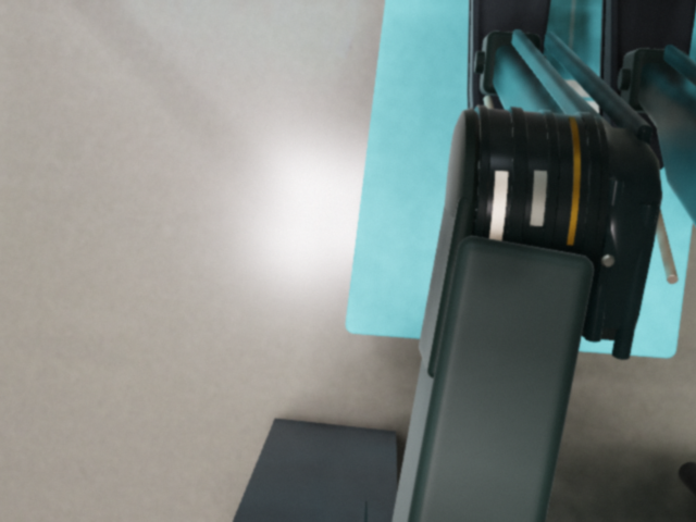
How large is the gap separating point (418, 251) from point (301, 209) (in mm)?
141

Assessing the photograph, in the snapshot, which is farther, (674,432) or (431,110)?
(674,432)

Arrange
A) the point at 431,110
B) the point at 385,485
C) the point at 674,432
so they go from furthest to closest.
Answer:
the point at 674,432 > the point at 431,110 > the point at 385,485

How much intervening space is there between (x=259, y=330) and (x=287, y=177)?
0.18m

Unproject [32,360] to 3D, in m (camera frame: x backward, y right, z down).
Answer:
(-1.130, -0.365, 0.115)

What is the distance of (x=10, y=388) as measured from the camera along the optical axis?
3.724 feet

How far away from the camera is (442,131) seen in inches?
40.92

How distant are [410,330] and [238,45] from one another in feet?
1.20

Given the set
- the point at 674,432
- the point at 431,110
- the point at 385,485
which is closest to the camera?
the point at 385,485

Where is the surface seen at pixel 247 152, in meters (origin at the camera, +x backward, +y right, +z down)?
(-1.088, -0.112, -0.120)

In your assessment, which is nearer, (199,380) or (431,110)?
(431,110)

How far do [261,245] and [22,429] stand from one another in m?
0.36

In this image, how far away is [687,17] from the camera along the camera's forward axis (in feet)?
3.19

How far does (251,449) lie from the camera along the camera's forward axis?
1132 mm

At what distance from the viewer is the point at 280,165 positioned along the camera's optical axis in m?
1.09

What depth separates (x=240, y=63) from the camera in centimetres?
107.6

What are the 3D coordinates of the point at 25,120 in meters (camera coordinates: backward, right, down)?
(-1.095, -0.361, -0.158)

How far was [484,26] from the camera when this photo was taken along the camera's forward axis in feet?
3.22

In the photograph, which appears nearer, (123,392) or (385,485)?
(385,485)

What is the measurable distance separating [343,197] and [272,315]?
157 millimetres

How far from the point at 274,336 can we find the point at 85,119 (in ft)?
1.06

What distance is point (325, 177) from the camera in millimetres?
1088

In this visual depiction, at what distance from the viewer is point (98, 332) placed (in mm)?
1122
